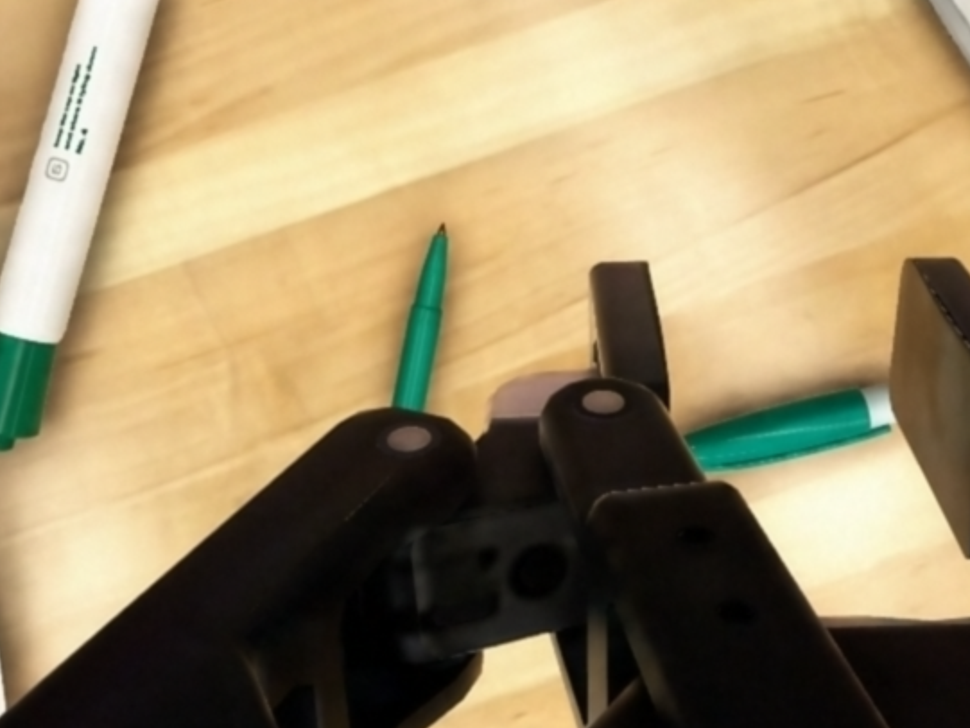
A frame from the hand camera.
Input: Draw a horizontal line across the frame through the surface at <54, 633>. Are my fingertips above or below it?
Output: In the frame, the fingertips are above the surface at <54, 633>.
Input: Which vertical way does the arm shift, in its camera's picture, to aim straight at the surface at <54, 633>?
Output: The answer is down.
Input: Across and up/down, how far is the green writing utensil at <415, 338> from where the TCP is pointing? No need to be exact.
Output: The move is 2 in left and 3 in down.
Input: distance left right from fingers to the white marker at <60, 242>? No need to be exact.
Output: I'd say 6 in left.
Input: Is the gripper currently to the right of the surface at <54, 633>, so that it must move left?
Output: yes
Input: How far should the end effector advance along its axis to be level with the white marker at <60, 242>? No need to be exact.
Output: I'd say 5 in.
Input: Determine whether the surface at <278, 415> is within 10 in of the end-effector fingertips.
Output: yes
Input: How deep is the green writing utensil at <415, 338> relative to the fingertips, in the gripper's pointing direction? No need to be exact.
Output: 5 in or so.
